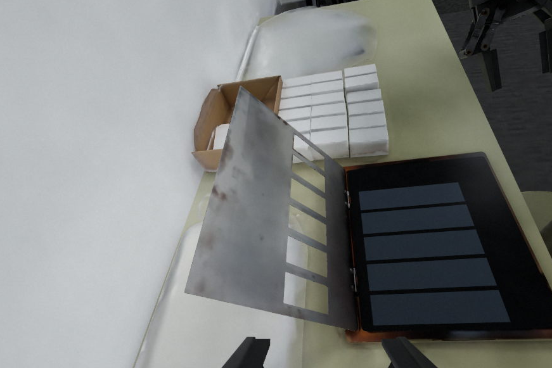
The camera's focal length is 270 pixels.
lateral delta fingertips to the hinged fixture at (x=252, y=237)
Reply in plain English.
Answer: From here, 7.1 cm left.
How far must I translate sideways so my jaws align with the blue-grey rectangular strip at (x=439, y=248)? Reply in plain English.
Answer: 18.6 cm right, more or less.
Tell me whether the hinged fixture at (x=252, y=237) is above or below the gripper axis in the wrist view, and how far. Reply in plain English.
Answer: Nudge it 5.5 cm up.
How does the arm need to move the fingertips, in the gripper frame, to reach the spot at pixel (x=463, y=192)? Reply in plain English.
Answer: 25.0 cm right, 12.5 cm up and 31.4 cm forward to reach the spot at pixel (x=463, y=192).
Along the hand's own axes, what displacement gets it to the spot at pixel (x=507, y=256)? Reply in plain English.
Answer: Using the gripper's own axes, the move from the fingertips to the spot at pixel (x=507, y=256) is 27.5 cm right, 2.5 cm up and 25.4 cm forward.
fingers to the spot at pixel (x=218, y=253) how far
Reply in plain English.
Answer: That's about 15.5 cm.
